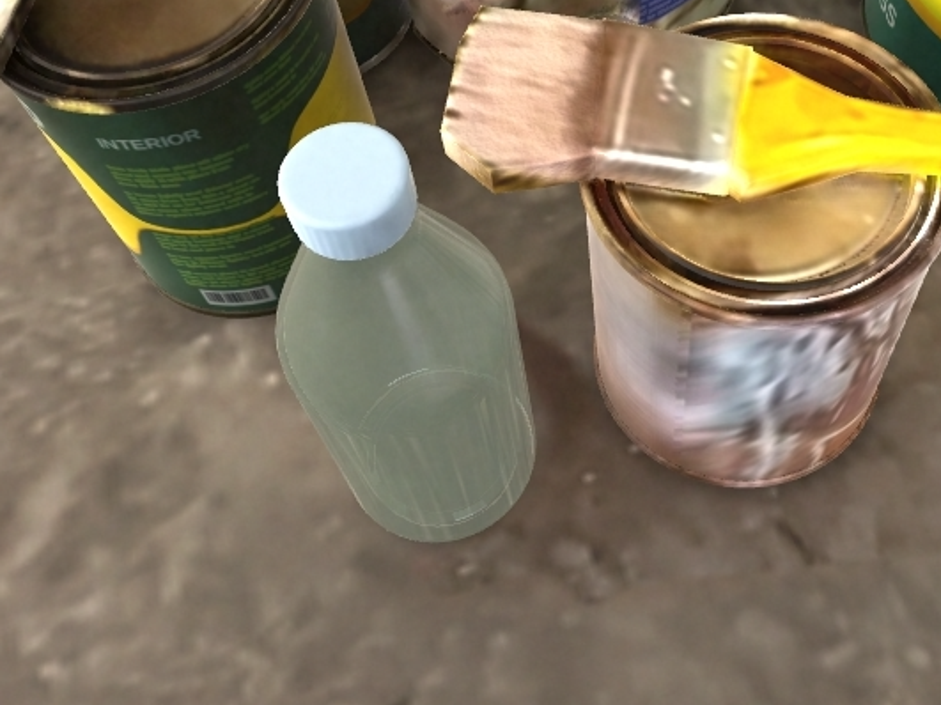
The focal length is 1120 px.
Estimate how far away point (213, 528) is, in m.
0.396
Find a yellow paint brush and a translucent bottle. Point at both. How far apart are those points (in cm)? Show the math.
Yellow paint brush: pixel (521, 119), depth: about 31.0 cm
Translucent bottle: pixel (442, 349), depth: about 29.4 cm
Offset across the image: about 6.5 cm
Depth offset = 31.0 - 29.4 = 1.6 cm
Distance = sqrt(offset across the image^2 + depth offset^2) = sqrt(6.5^2 + 1.6^2) = 6.7 cm
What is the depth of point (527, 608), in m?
0.377
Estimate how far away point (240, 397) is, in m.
0.424
